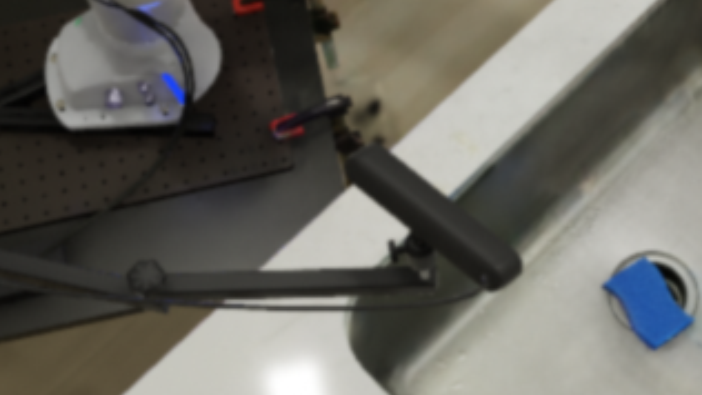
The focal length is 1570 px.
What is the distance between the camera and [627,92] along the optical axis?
2061 millimetres

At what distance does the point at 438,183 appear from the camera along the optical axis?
1870mm

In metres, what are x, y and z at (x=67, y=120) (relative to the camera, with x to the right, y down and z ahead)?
(-0.356, -0.098, 2.044)

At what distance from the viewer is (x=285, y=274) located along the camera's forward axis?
55.13 inches

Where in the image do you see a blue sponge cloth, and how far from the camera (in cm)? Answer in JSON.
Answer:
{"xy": [647, 282], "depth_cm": 202.9}

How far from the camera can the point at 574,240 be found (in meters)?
2.08

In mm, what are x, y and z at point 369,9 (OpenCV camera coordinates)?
(37, -368, 3086)

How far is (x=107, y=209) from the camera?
2021 millimetres

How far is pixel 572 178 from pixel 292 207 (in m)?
0.38

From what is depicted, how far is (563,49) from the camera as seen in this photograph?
6.333 feet

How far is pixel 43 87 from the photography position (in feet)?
6.91

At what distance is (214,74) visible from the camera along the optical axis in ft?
6.74
